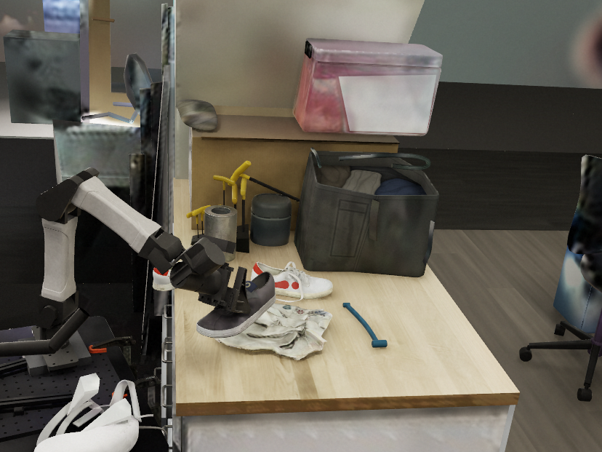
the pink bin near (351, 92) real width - 0.23 metres
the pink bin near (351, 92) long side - 0.48 metres
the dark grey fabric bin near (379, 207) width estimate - 0.44 metres
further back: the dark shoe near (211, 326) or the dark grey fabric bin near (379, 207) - the dark grey fabric bin
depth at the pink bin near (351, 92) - 2.50 metres
